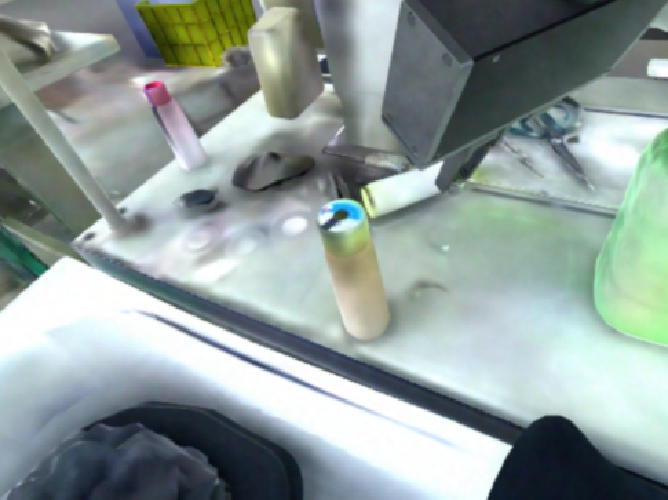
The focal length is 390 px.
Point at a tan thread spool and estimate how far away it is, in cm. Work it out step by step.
Position in the image: (360, 261)
Opposite edges: (330, 275), (378, 263)
Apparent size = √((378 − 330)² + (275 − 263)²) = 49 px
Real size ≈ 3.3 cm
Depth = focal length × real size / apparent size = 390 × 3.3 / 49 = 26.3 cm
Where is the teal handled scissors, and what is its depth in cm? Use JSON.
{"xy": [558, 143], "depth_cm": 43.3}
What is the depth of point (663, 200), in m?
0.21
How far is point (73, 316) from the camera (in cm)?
36.7
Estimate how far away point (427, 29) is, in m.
0.15
